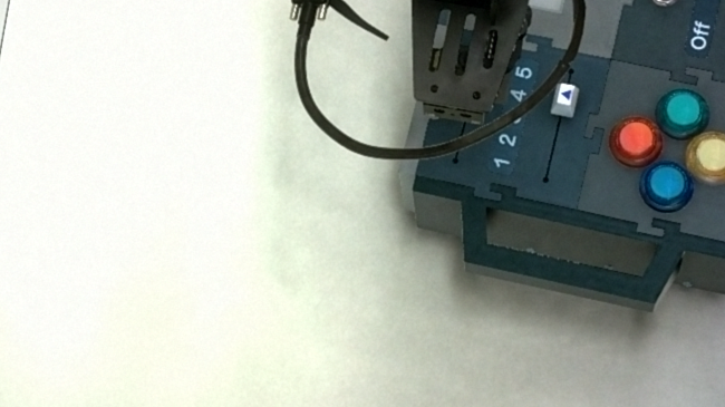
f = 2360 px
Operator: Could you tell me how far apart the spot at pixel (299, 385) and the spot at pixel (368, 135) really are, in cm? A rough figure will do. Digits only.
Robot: 17
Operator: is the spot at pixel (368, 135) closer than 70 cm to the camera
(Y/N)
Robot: N
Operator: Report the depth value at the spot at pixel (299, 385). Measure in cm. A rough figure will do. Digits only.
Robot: 149
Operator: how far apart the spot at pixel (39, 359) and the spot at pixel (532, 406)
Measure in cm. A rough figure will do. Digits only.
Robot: 31
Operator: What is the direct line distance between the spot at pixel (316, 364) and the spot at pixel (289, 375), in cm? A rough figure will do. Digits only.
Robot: 2
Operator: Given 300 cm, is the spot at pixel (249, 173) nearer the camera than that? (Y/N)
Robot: Y
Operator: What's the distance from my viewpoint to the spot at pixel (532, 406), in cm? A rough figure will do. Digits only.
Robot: 147
